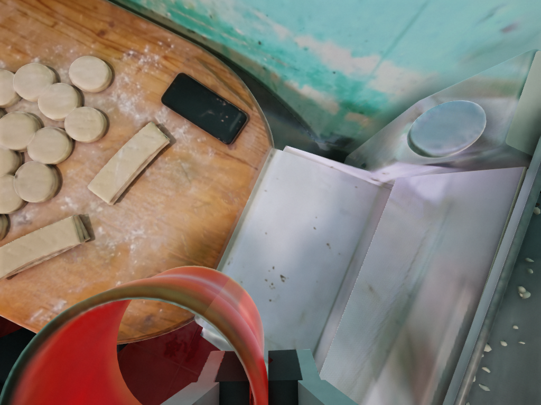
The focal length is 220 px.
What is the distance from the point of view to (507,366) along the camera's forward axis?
164 mm

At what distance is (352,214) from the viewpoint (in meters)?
0.371

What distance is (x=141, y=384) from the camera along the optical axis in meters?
1.023

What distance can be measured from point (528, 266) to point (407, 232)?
0.102m

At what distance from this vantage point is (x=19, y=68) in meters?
0.412

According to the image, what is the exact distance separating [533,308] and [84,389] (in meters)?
0.286

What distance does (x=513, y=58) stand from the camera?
20.4 centimetres

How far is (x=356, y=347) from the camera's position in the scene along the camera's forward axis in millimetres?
261

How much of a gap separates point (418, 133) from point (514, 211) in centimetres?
9.9

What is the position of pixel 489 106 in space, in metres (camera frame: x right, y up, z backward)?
(0.207, 0.091, -0.205)

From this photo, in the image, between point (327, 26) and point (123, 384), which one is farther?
point (327, 26)

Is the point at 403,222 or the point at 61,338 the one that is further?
the point at 403,222

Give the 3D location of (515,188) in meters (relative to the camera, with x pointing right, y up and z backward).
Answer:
(0.216, 0.012, -0.191)

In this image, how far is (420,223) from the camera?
10.05 inches

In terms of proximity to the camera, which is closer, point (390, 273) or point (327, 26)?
point (390, 273)

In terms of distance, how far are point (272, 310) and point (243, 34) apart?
19.68 inches

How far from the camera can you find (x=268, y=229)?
0.392 meters
